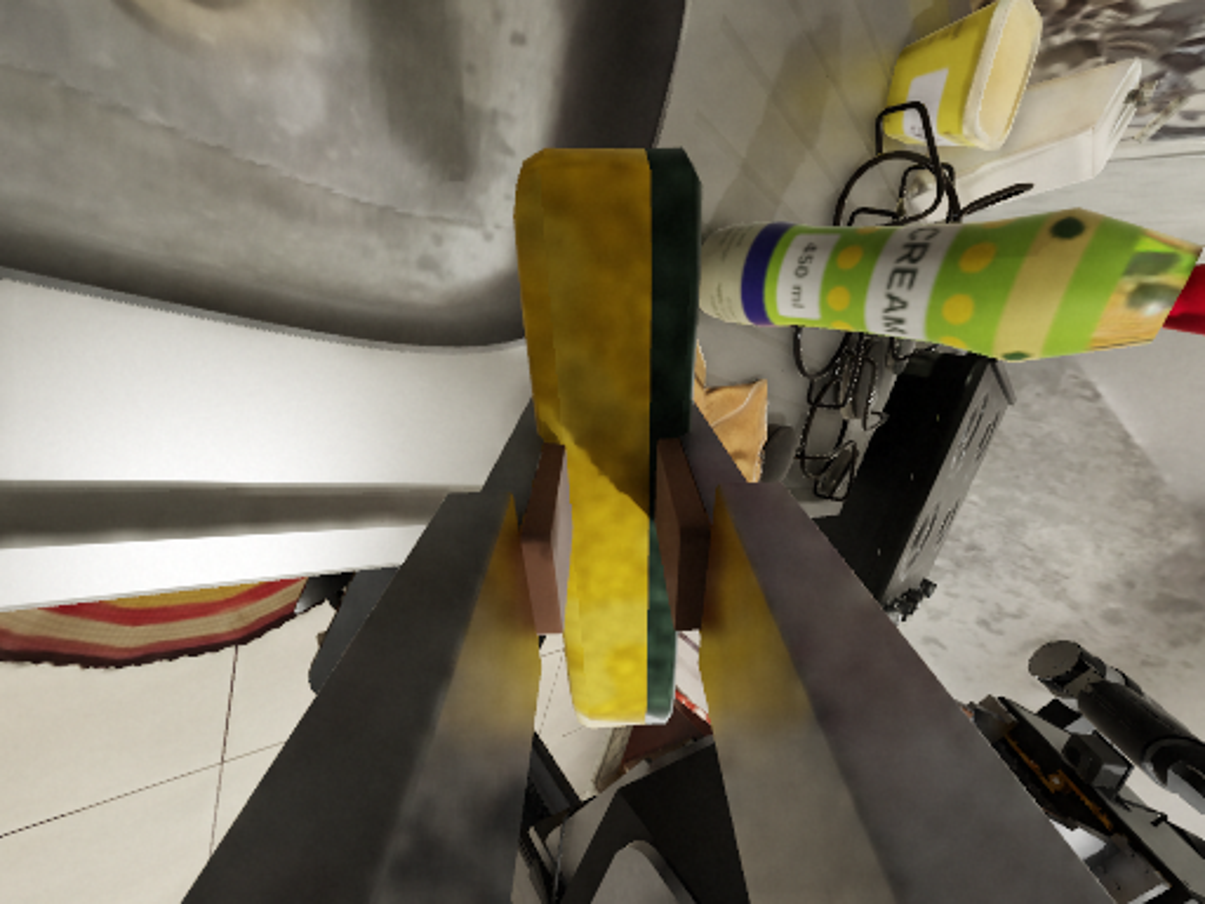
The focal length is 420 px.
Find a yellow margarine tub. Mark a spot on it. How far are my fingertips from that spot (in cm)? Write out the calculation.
Where the fingertips would meet: pixel (609, 414), depth ~ 8.6 cm
Yellow margarine tub: pixel (949, 50), depth ~ 34.8 cm
Forward = object depth - fingertip depth = 34.8 - 8.6 = 26.2 cm
Right of the fingertips ~ 28.3 cm
Down from the fingertips ~ -32.1 cm
Total distance = sqrt(forward**2 + right**2 + down**2) = sqrt(26.2**2 + 28.3**2 + (-32.1)**2) = 50.2 cm
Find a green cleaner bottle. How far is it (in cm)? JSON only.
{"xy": [1107, 262], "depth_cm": 16.6}
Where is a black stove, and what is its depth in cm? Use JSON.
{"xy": [921, 507], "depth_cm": 71.4}
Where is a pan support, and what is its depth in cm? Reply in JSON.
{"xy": [940, 173], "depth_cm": 35.3}
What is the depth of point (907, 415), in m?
0.743
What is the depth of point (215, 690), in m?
0.935
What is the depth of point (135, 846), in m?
0.938
